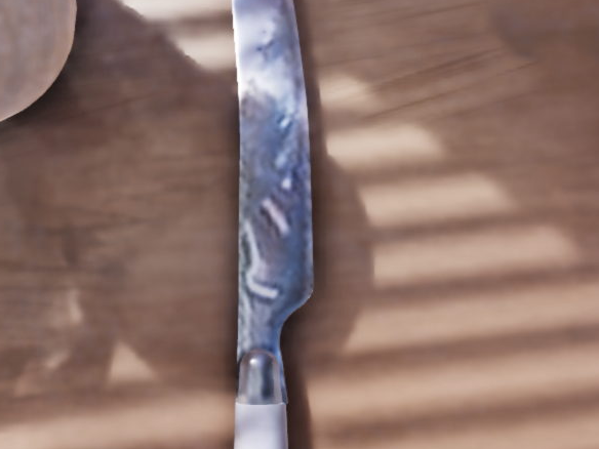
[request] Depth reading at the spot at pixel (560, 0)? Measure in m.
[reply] 0.150m
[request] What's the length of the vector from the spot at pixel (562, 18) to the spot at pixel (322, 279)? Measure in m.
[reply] 0.109m
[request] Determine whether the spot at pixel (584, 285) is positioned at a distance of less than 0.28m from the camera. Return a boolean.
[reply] true
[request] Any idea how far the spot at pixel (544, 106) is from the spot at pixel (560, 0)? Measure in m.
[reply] 0.035m
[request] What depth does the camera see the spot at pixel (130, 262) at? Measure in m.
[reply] 0.136m
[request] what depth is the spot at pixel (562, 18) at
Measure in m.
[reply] 0.149m
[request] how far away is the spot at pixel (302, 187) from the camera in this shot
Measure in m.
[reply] 0.133m
